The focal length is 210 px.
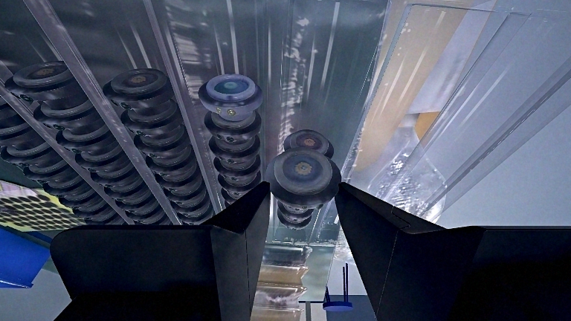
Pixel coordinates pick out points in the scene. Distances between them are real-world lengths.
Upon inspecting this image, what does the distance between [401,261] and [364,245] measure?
0.82 inches

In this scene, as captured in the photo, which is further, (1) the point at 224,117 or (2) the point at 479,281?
(1) the point at 224,117

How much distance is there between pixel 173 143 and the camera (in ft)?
0.509

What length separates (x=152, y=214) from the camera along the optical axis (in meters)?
0.226

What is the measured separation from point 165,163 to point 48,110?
72 millimetres

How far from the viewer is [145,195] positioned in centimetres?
21.4

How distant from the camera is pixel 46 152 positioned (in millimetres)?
166

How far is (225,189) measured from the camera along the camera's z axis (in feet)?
0.599

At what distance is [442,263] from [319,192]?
0.194ft

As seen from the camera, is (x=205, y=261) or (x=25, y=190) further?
(x=25, y=190)

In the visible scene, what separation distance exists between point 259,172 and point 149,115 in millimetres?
95

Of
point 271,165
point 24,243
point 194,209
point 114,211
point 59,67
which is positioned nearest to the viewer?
point 271,165

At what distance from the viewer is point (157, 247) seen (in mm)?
38

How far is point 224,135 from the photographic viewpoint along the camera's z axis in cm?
13.6

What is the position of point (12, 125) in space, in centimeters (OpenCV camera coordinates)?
(-19.1, -2.4, 14.9)

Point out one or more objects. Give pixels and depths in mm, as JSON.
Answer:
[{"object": "black round flanged components", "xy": [152, 88], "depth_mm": 126}, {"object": "blue-grey round flanged component", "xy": [222, 96], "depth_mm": 122}, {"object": "dark round flanged component", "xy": [295, 168], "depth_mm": 110}]

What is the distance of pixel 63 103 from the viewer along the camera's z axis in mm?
133

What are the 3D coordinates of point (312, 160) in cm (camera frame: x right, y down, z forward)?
(1.5, 0.0, 11.5)
